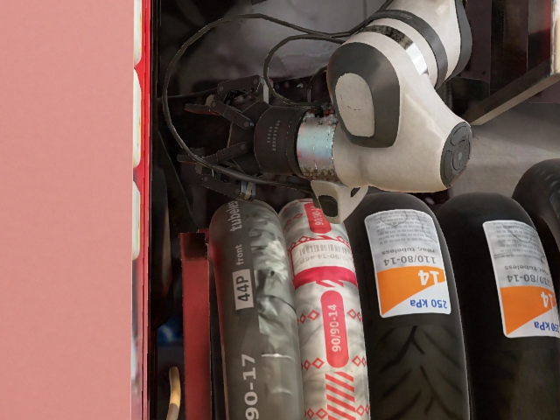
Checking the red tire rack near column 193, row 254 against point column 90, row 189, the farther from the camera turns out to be the red tire rack near column 193, row 254.
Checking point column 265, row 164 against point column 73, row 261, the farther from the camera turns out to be point column 265, row 164.
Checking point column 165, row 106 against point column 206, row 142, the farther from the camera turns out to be point column 206, row 142.
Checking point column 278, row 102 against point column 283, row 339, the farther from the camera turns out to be point column 278, row 102.
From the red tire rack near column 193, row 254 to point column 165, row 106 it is 0.36 m.
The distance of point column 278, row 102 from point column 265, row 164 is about 1.27 m.
